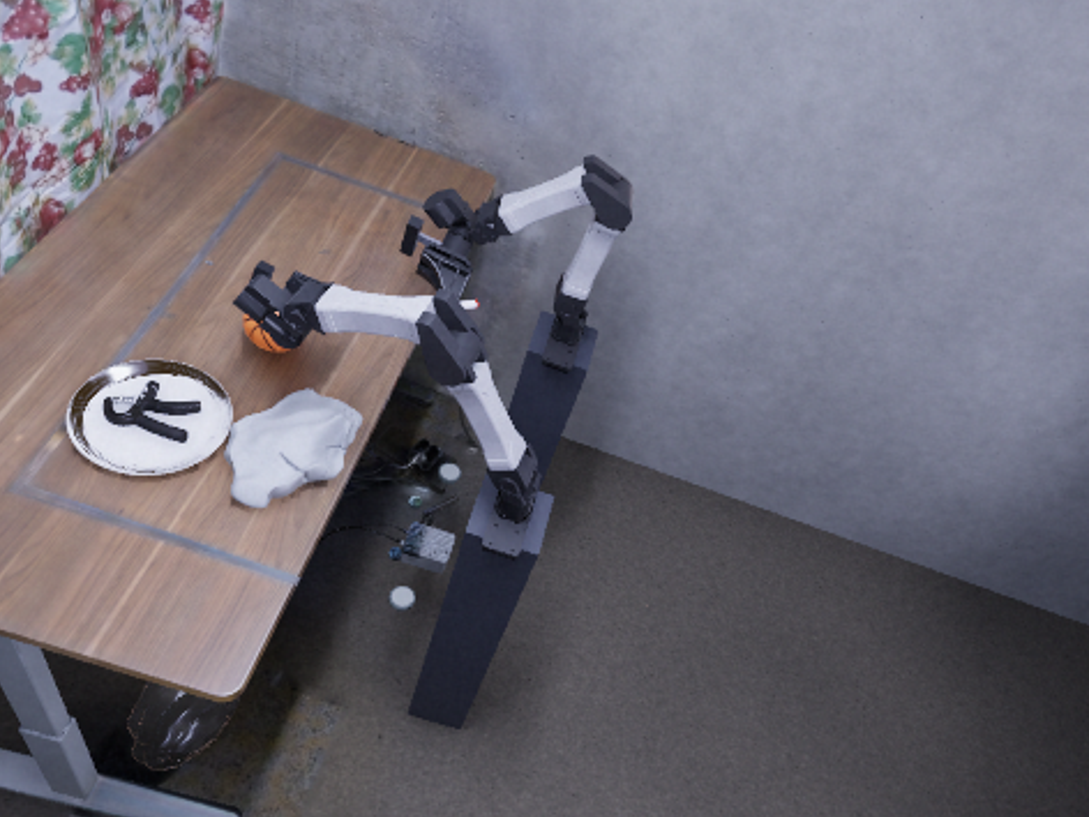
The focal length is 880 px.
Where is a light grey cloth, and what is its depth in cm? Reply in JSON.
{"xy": [294, 446], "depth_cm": 152.9}
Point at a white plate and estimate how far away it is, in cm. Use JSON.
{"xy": [118, 441], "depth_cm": 151.0}
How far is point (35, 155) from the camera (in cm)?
166.2
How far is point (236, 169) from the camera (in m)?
2.030
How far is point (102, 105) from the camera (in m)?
1.818
